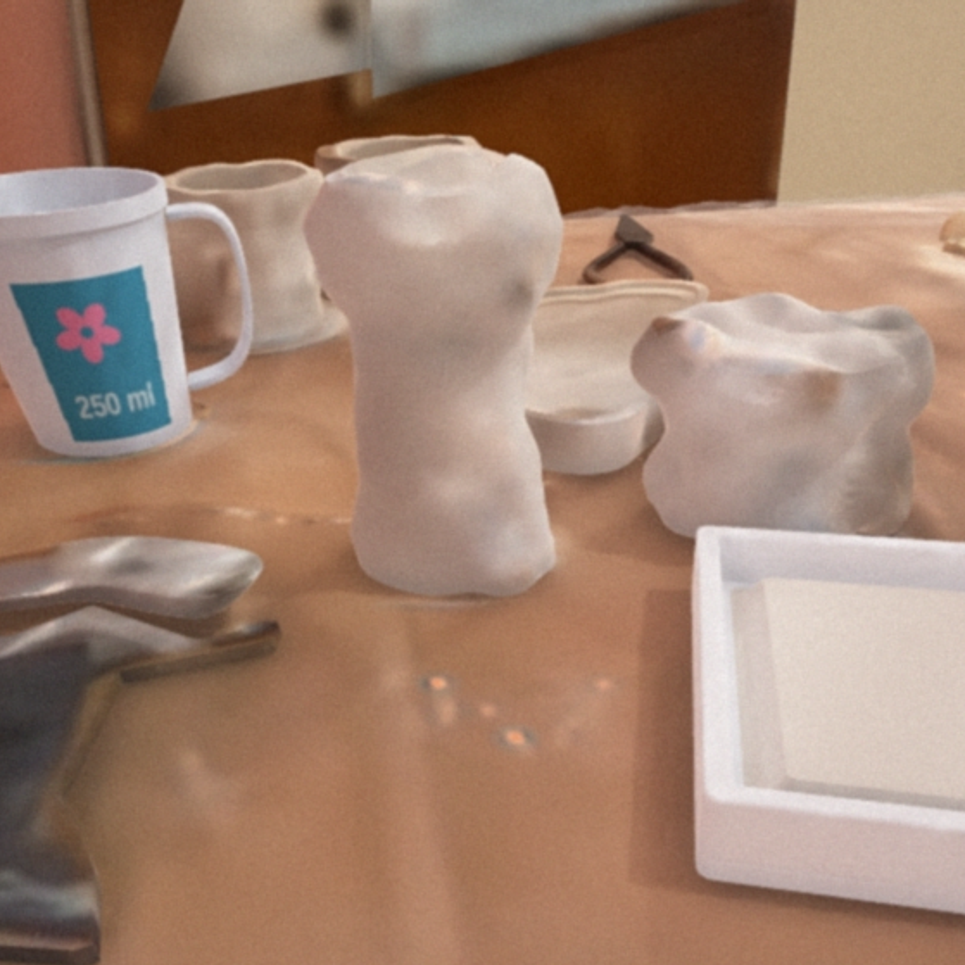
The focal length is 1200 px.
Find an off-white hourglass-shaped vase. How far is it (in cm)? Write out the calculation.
Location: (458, 344)
Endpoints: (432, 145), (432, 593)
Span in the image = 593 - 145 = 448 px
True span ≈ 11.8 cm
Depth = focal length · true span / span in the image = 1200 · 11.8 / 448 = 31.6 cm
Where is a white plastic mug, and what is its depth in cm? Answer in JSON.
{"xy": [50, 273], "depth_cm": 38.9}
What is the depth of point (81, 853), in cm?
23.1
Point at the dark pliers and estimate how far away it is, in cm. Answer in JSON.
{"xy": [637, 235], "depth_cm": 65.2}
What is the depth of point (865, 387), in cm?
31.4
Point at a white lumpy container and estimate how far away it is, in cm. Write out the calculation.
Location: (796, 385)
Endpoints: (662, 414), (920, 414)
Span in the image = 920 - 662 = 258 px
True span ≈ 6.8 cm
Depth = focal length · true span / span in the image = 1200 · 6.8 / 258 = 31.6 cm
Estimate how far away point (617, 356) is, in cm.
44.8
